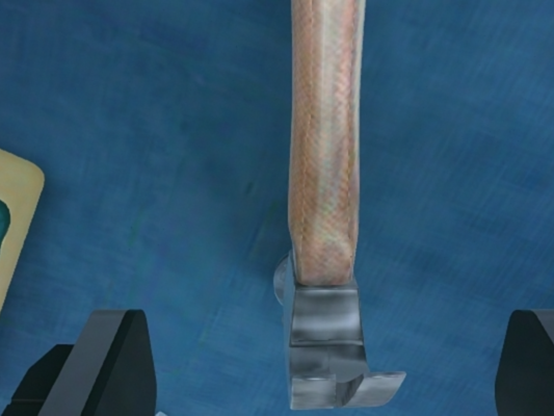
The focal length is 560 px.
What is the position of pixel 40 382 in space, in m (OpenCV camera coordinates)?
(-0.032, 0.024, 0.077)

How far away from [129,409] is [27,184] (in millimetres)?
124

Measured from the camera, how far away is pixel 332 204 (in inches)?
5.34

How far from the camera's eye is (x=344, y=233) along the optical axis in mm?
139

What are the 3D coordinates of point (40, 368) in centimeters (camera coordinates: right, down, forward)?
(-3.3, 2.2, 8.0)

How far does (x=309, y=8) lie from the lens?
4.80 inches

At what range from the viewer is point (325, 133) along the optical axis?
0.13 meters

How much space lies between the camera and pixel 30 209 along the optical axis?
0.19 m

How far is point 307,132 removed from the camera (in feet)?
0.43

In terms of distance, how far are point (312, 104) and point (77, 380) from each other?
80mm

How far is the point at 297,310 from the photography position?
144mm

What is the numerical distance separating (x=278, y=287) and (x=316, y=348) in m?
0.05

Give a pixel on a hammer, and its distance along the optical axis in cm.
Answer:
(309, 285), 14.4 cm

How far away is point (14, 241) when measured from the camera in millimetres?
190

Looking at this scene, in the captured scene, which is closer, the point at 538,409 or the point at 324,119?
the point at 538,409

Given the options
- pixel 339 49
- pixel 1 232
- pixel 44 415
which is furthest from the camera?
pixel 1 232

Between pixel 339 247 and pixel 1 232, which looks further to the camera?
pixel 1 232
